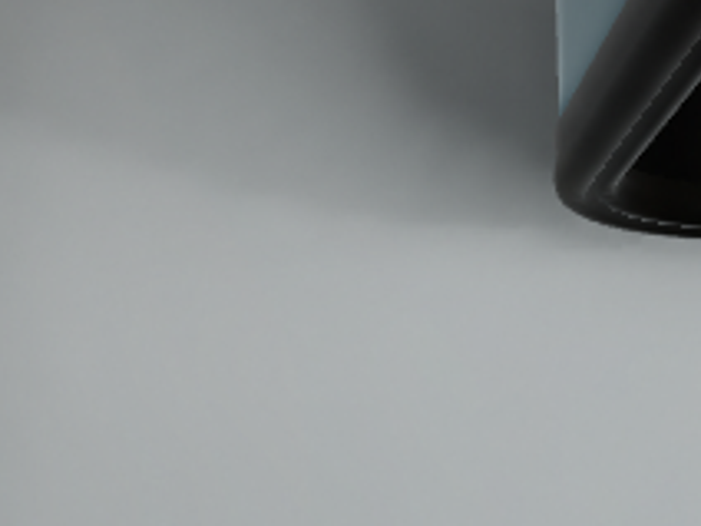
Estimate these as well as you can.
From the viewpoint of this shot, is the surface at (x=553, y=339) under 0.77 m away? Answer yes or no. yes
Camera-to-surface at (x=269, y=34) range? 0.460 m
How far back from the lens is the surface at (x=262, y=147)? 0.455 m
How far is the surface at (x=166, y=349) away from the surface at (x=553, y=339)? 0.093 m
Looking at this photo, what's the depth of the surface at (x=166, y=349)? 0.444 m
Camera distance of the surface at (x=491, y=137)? 0.456 m
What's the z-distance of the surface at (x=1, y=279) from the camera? 0.447 m
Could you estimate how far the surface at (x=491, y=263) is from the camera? 0.450 m
